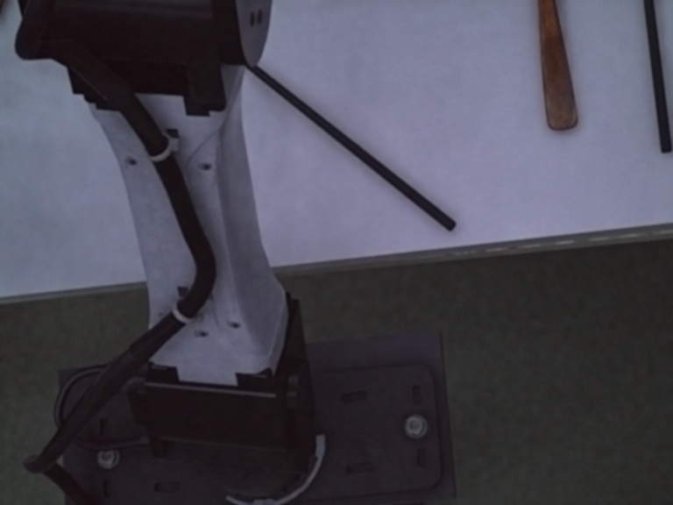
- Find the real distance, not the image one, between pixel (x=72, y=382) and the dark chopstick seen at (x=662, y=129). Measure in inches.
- About 14.2 inches
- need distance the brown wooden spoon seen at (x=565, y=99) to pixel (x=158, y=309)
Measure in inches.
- About 12.1 inches
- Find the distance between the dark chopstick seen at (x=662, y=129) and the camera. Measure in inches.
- About 42.5 inches
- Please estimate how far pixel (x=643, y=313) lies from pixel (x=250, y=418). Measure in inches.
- About 32.2 inches
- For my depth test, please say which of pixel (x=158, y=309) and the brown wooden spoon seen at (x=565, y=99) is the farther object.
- The brown wooden spoon seen at (x=565, y=99)
